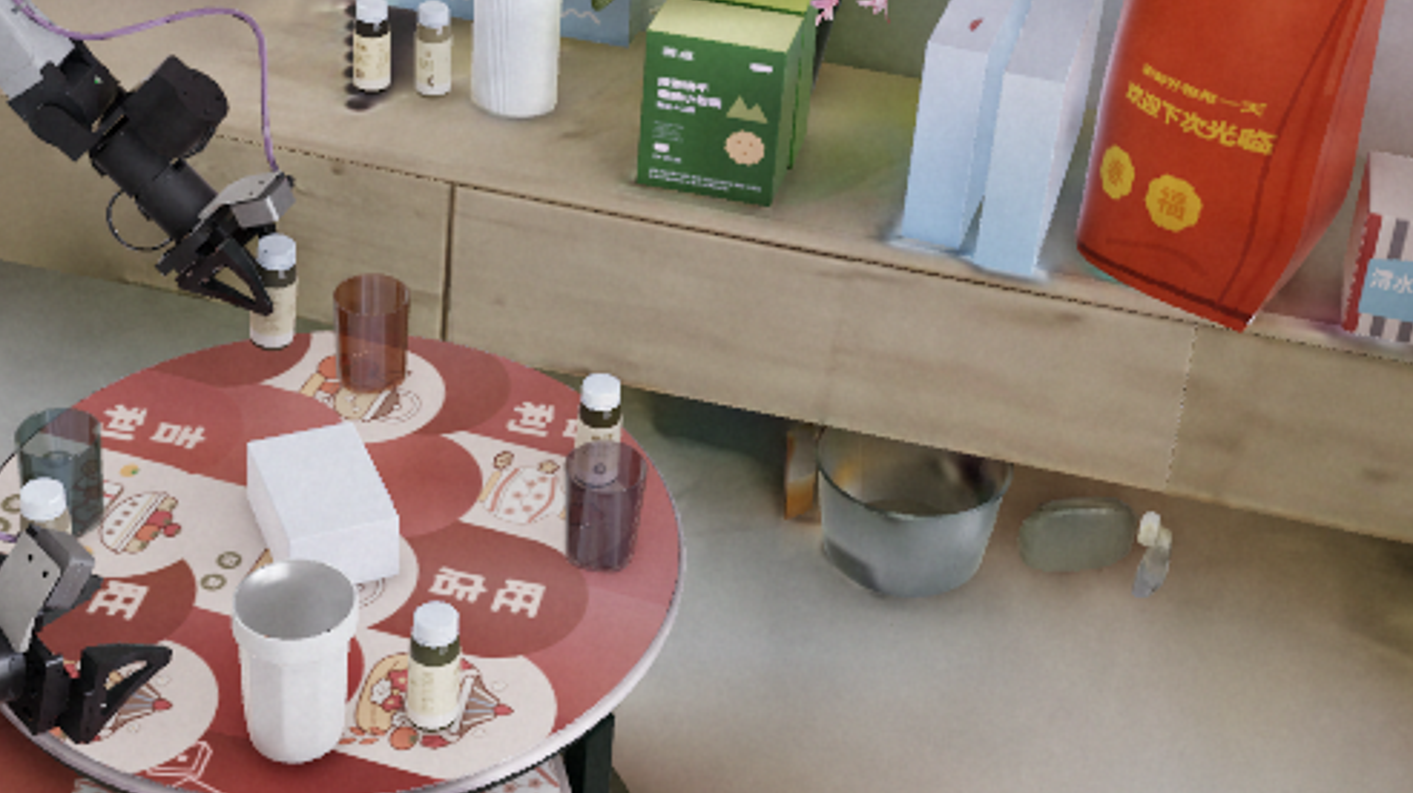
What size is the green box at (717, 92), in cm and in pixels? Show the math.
Actual span ≈ 20.0 cm
Opposite edges: (707, 194), (727, 6)
Apparent span = √((727 - 707)² + (194 - 6)²) = 189 px
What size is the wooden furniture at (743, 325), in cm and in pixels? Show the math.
Actual span ≈ 79.6 cm
Opposite edges: (450, 270), (1179, 407)
Apparent span = √((1179 - 450)² + (407 - 270)²) = 742 px
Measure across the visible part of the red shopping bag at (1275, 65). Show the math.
Actual span ≈ 25.8 cm
Opposite edges: (1114, 33), (1369, 84)
Apparent span = √((1369 - 1114)² + (84 - 33)²) = 260 px
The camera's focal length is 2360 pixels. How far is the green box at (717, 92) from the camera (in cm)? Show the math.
Depth = focal length · actual span / apparent span = 2360 · 20.0 / 189 = 249.7 cm
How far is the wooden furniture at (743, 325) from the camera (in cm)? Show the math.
Depth = focal length · actual span / apparent span = 2360 · 79.6 / 742 = 253.2 cm
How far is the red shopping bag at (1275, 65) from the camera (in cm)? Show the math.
Depth = focal length · actual span / apparent span = 2360 · 25.8 / 260 = 234.2 cm
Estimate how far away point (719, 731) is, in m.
2.43
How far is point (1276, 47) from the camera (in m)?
2.28
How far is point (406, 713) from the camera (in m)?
1.82
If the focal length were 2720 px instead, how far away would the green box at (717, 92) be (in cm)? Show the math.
Depth = focal length · actual span / apparent span = 2720 · 20.0 / 189 = 287.8 cm
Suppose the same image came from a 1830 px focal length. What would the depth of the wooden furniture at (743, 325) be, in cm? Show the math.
Depth = focal length · actual span / apparent span = 1830 · 79.6 / 742 = 196.3 cm
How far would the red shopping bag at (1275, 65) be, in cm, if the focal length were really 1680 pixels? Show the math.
Depth = focal length · actual span / apparent span = 1680 · 25.8 / 260 = 166.7 cm
